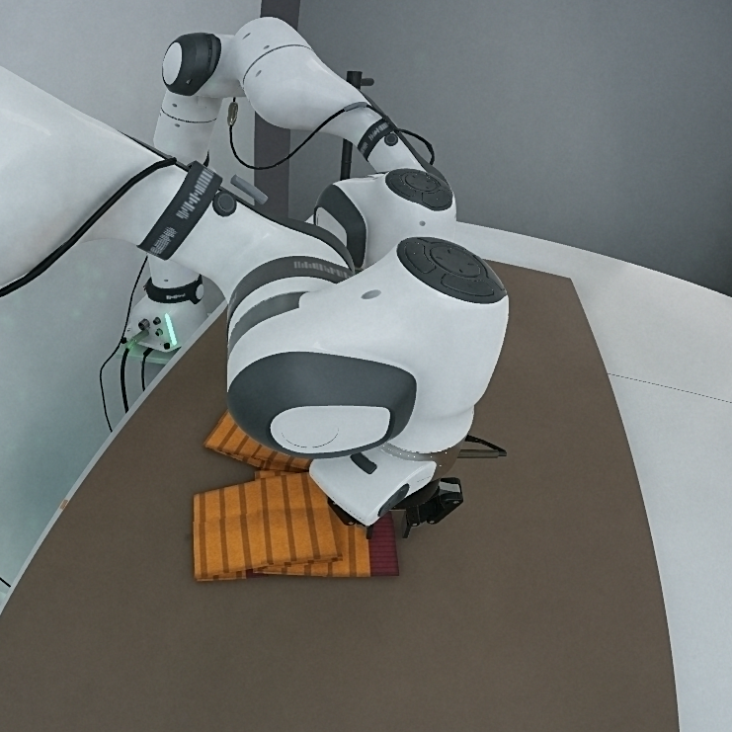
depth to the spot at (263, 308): 266 millimetres.
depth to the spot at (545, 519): 533 millimetres.
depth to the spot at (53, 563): 427 millimetres.
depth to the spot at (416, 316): 240 millimetres.
